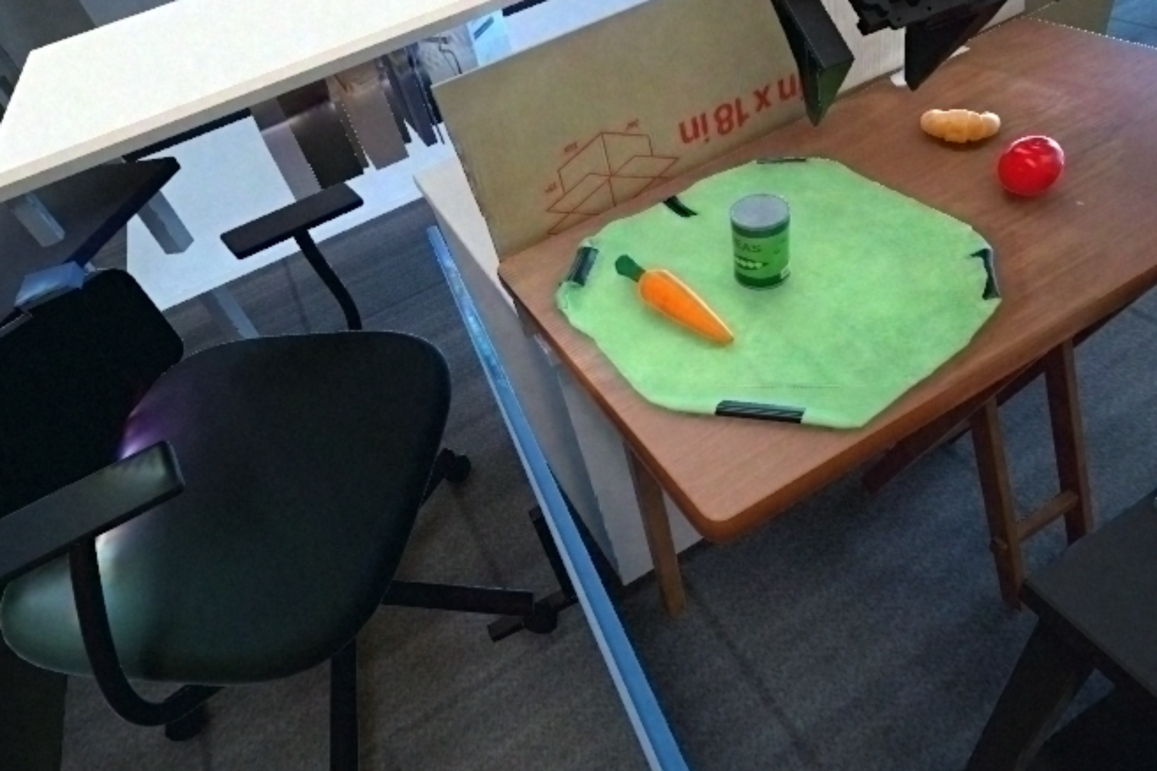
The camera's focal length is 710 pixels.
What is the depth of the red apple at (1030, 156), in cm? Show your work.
Real size ≈ 4.6 cm
Opposite edges: (1030, 135), (1030, 194)
Size in pixels = 194 - 135 = 59 px
Depth = focal length × real size / size in pixels = 710 × 4.6 / 59 = 55.4 cm
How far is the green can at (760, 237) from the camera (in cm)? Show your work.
Real size ≈ 7.3 cm
Opposite edges: (760, 194), (760, 290)
Size in pixels = 290 - 194 = 96 px
Depth = focal length × real size / size in pixels = 710 × 7.3 / 96 = 54.0 cm
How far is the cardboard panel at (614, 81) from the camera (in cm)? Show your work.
Real size ≈ 16.8 cm
Opposite edges: (590, 22), (658, 187)
Size in pixels = √((658 - 590)² + (187 - 22)²) = 178 px
Depth = focal length × real size / size in pixels = 710 × 16.8 / 178 = 67.0 cm
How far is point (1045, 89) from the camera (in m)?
0.69
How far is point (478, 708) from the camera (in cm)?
105.2
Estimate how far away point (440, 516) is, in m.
1.32
